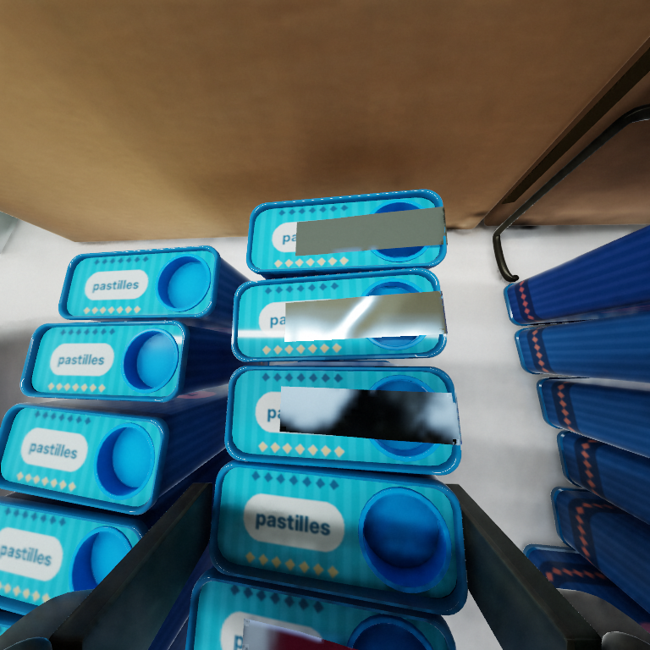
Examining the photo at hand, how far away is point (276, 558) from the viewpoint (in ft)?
0.207

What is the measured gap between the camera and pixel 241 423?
72 mm

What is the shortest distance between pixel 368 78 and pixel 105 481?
0.196 meters

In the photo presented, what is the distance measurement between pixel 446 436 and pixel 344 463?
0.035 meters

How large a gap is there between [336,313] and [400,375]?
3.2 cm

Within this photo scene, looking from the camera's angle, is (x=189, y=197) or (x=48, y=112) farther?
(x=189, y=197)

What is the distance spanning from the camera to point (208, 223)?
0.559 ft

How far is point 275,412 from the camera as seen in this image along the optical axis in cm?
7.1

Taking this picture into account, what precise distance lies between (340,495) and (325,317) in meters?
0.061

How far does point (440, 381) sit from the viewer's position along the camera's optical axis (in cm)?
6.6

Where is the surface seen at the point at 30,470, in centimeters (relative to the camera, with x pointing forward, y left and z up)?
(8.1, 12.6, -6.2)

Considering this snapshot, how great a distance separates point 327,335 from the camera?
0.073 meters

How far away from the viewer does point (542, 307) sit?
122 millimetres

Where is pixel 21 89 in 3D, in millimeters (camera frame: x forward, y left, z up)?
(86, 138, 108)

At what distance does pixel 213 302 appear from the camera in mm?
82

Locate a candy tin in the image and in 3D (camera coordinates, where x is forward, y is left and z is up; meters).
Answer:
[105,364], at (0.084, 0.098, -0.018)

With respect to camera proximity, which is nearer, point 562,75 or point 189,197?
point 562,75

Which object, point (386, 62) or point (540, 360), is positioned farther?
point (540, 360)
